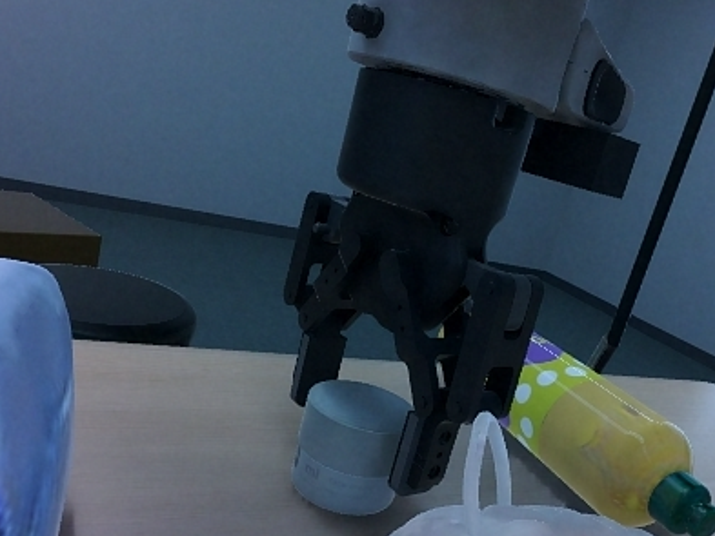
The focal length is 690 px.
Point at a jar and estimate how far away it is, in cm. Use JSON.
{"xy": [330, 495], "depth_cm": 30.9}
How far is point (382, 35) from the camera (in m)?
0.249
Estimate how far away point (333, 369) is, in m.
0.353
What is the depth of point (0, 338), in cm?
18.5
